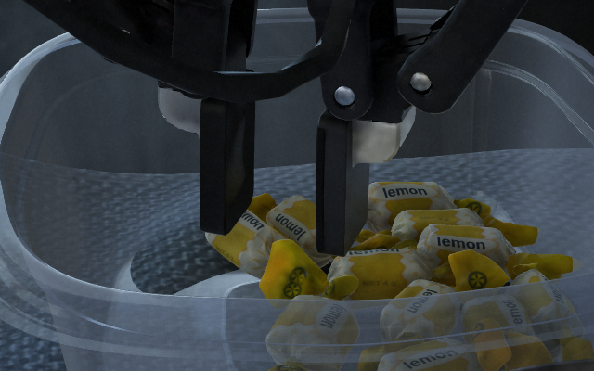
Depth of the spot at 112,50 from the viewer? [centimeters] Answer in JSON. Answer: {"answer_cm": 22.4}
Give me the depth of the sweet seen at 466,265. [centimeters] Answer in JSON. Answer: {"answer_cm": 40.4}
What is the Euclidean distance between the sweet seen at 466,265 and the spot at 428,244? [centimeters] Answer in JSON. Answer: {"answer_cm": 1.8}
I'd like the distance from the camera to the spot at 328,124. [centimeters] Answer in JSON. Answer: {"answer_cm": 36.5}
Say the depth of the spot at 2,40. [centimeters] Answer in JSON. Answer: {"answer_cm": 62.2}
